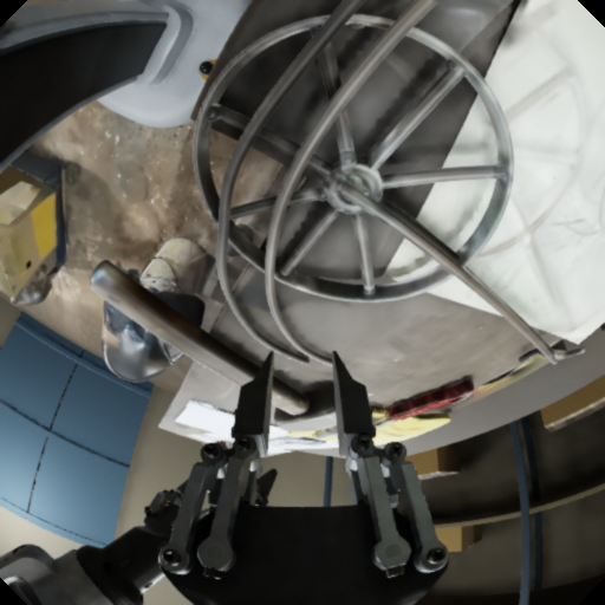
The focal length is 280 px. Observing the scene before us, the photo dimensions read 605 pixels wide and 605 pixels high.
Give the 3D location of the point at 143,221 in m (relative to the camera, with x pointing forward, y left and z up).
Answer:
(1.236, 0.808, 0.412)

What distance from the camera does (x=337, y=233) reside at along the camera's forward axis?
0.537 ft

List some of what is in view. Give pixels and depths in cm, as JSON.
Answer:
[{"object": "curved metal rod", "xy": [357, 73], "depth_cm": 7.6}, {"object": "curved grey rod", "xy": [259, 122], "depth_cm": 9.6}, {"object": "pale yellowish cylinder", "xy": [184, 259], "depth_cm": 123.3}, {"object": "metal wheel", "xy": [347, 182], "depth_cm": 11.9}, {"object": "white paper sheet", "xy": [216, 418], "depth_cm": 47.1}]

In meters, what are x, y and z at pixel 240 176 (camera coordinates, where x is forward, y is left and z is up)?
(1.047, 0.252, 0.510)

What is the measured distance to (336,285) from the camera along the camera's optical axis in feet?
0.608

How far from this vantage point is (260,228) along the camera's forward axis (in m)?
0.946

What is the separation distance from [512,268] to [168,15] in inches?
31.80

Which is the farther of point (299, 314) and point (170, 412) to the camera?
point (170, 412)

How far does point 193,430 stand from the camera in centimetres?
61.0

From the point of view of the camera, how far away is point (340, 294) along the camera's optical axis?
0.592ft

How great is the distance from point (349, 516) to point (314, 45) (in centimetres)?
16.0

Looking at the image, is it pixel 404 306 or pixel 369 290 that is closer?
pixel 369 290

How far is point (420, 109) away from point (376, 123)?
0.085ft

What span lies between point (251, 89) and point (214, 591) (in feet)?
0.624

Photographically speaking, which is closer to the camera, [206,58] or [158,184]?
[206,58]

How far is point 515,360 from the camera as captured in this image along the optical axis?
0.261 m

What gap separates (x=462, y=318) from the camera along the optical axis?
212 mm

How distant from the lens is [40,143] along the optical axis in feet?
2.729
